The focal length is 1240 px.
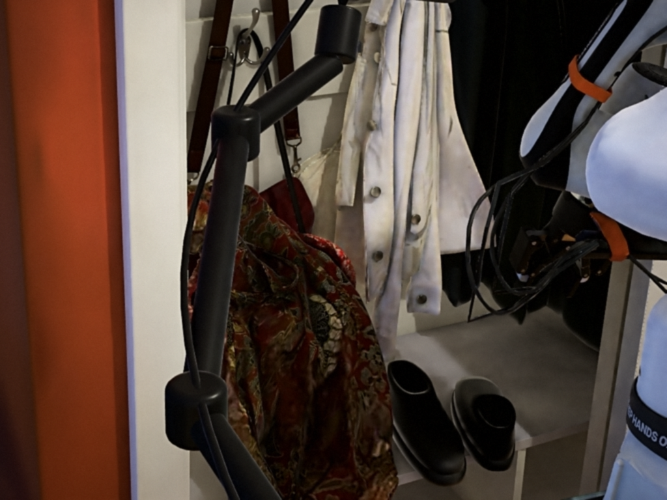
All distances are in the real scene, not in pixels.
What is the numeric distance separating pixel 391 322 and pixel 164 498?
693 millimetres

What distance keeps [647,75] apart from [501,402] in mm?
718

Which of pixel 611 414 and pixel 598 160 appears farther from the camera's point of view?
pixel 611 414

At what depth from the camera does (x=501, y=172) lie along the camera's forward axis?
2081 mm

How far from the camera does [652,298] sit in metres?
1.653

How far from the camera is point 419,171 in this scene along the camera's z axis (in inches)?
76.26

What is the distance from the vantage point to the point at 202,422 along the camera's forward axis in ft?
2.217

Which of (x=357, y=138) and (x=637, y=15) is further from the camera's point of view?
(x=357, y=138)

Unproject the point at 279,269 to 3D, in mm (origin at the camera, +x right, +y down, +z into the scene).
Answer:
(-81, 29, 1845)

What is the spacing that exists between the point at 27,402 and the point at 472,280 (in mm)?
481

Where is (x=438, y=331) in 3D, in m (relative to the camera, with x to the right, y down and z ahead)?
(0.195, 0.150, 2.289)

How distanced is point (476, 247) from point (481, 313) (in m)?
0.321

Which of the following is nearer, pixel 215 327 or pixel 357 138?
pixel 215 327

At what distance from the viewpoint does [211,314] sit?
75.0cm

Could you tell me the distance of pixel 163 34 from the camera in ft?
3.787

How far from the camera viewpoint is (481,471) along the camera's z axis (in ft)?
6.874

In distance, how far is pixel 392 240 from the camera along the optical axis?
1947mm
